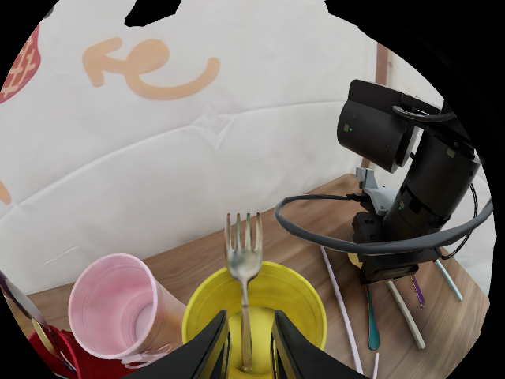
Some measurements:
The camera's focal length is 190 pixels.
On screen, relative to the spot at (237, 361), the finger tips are higher.
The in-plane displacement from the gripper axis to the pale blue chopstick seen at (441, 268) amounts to 12.9 inches to the right and 3.1 inches down.
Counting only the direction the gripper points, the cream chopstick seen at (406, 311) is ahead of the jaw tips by 2.2 inches.
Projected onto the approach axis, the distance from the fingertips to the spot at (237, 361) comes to 1.6 inches.
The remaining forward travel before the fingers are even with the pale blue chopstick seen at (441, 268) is 3.6 inches.
